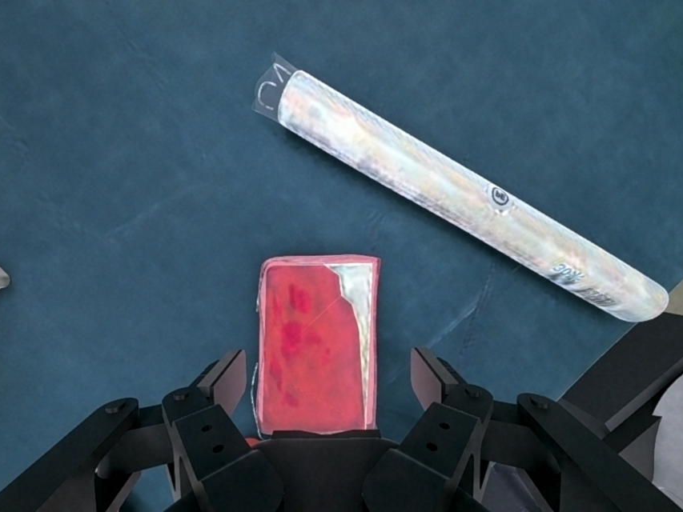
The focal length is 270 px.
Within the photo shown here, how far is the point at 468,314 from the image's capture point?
8.72 inches

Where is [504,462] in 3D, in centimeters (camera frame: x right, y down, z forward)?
(5.1, 6.6, 8.8)

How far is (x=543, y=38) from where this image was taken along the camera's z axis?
22.1 centimetres

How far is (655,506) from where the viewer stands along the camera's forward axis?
5.6cm

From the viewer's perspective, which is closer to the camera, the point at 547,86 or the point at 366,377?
the point at 366,377

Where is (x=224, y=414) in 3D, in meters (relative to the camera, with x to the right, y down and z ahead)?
(-0.033, 0.045, 0.073)

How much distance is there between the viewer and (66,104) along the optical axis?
177 millimetres

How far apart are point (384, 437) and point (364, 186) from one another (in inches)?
7.88

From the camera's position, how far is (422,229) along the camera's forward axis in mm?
214

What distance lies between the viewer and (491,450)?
0.089 metres

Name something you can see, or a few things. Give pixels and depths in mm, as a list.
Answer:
- white long roll (386,141): 171 mm

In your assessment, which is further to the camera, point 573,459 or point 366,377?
point 366,377

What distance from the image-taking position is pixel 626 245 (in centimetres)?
23.8

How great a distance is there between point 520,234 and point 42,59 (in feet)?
1.147

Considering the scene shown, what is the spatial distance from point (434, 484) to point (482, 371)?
0.205 m

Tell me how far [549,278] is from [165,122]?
0.304m

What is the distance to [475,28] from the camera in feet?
0.701
